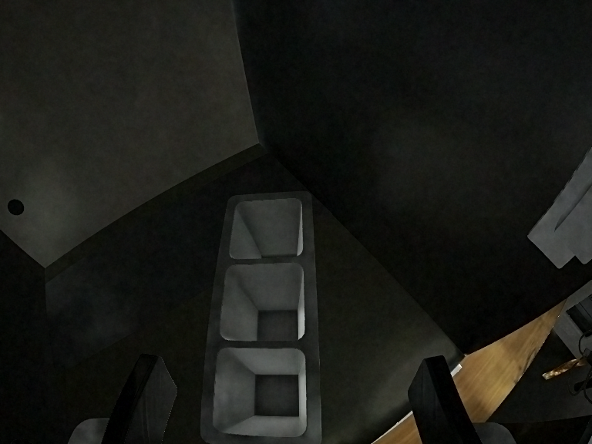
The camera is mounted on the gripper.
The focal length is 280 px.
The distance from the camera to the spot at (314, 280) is 13.1 centimetres.
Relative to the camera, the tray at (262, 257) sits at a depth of 20.2 centimetres.
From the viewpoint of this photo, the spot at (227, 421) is 10.4 centimetres away.
